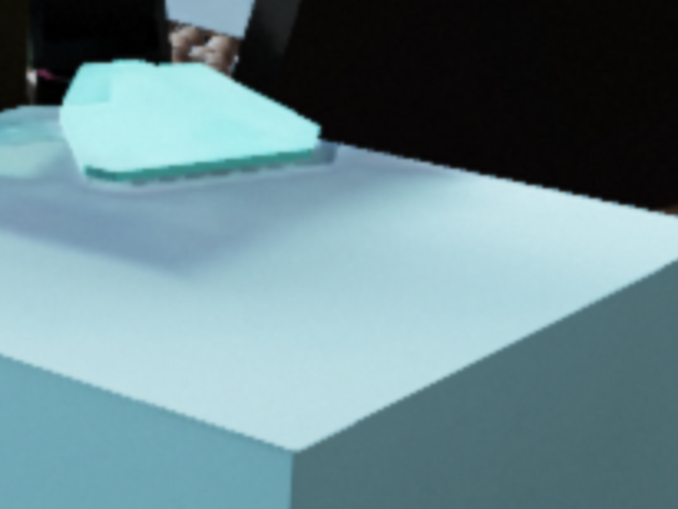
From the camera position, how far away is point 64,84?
2800mm

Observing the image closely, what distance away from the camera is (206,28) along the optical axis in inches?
131.61

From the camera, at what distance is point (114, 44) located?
2.837 meters

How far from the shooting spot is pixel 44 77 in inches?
110.60

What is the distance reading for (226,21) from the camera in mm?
3328

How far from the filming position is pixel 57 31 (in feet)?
9.222

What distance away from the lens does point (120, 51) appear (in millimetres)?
2819

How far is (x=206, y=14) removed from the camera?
131.56 inches
